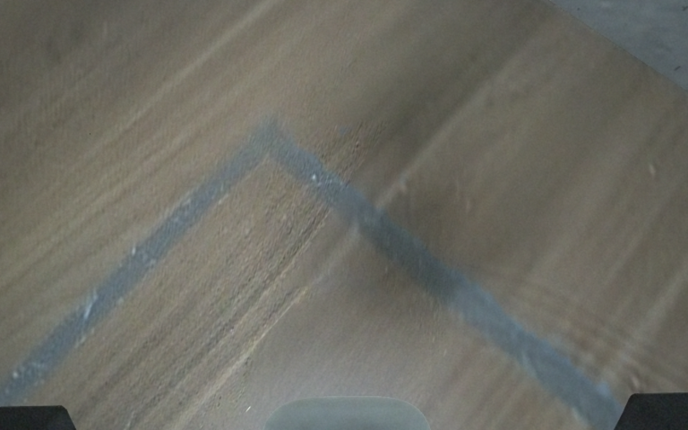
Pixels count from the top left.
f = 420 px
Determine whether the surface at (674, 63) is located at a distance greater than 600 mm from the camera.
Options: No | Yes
No
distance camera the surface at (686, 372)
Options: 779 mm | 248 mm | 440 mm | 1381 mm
248 mm
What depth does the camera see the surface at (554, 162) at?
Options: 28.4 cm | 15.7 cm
28.4 cm
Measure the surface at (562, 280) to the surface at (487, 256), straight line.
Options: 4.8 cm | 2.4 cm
4.8 cm
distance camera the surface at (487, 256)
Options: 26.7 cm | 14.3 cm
26.7 cm
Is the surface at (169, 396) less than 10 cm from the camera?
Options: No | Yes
No
